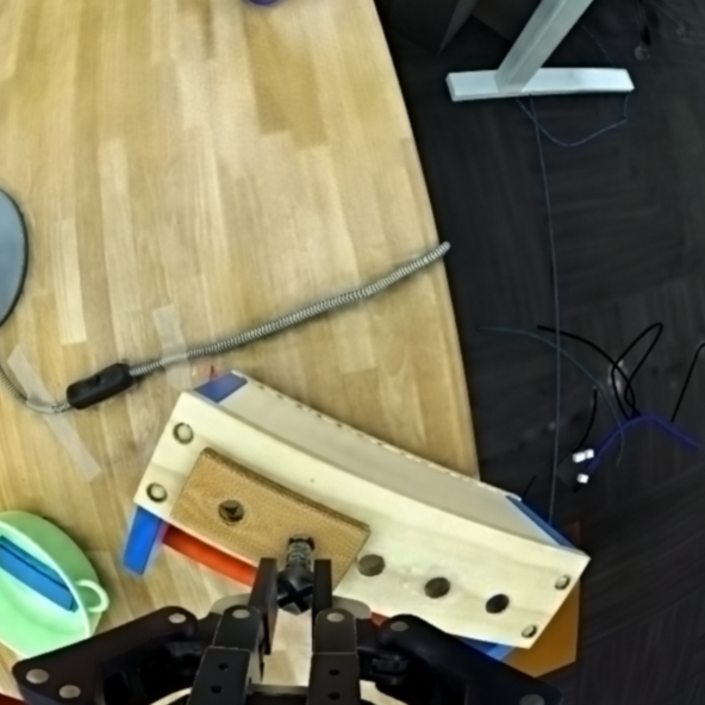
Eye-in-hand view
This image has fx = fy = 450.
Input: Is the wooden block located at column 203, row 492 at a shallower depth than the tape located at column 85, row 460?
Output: Yep.
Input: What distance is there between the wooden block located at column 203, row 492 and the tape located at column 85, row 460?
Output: 0.196 m.
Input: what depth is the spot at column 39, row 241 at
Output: 0.311 m.
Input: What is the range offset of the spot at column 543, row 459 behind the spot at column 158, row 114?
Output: 0.832 m.
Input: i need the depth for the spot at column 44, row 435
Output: 0.321 m.
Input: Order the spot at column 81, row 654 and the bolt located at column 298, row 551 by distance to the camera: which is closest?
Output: The spot at column 81, row 654.
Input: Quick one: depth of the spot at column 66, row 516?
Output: 0.326 m.
